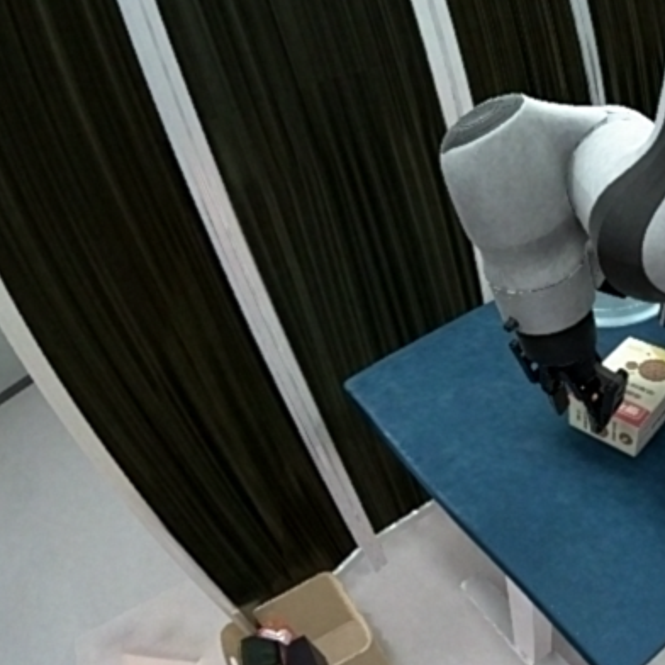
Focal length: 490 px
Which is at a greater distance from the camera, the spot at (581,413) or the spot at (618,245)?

spot at (581,413)

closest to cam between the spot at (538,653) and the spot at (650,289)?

spot at (650,289)

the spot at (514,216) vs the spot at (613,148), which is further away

spot at (514,216)

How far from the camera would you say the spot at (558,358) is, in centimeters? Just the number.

39.3

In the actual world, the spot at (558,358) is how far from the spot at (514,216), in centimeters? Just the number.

14.8

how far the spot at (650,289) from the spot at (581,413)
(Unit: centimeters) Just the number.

32.9

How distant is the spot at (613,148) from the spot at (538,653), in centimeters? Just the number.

101.3

